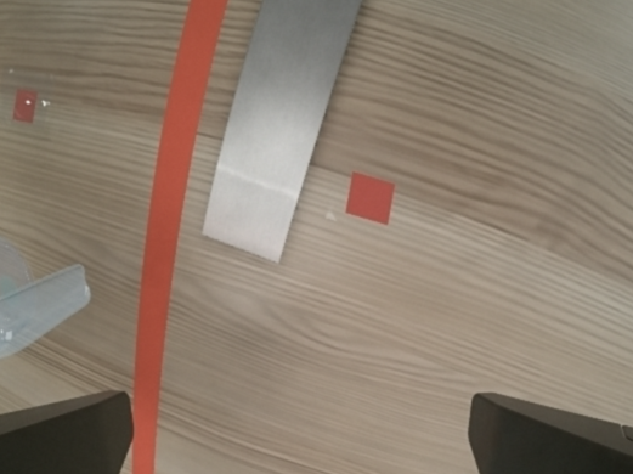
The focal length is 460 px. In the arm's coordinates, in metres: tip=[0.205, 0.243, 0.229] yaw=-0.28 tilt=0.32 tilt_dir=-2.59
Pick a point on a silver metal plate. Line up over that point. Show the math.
Silver metal plate: pixel (320, 12)
Spot straight below the gripper: (373, 238)
Offset right in the image ≈ -0.025 m
Offset up in the image ≈ 0.103 m
Image right, in the arm's axes = (cos(yaw), sin(yaw)) = (cos(-0.28), sin(-0.28)) = (0.961, -0.276)
Image up, in the arm's axes = (-sin(yaw), cos(yaw)) = (0.276, 0.961)
Move = offset right · image right + offset up · image up = -0.025 · (0.961, -0.276) + 0.103 · (0.276, 0.961) = (0.004, 0.106) m
Goal = tip + move = (0.205, 0.243) + (0.004, 0.106) = (0.209, 0.349) m
Distance to move = √(0.004² + 0.106²) = 0.106 m
Lined up already (within 0.02 m)? 0.106 ≥ 0.02, so no
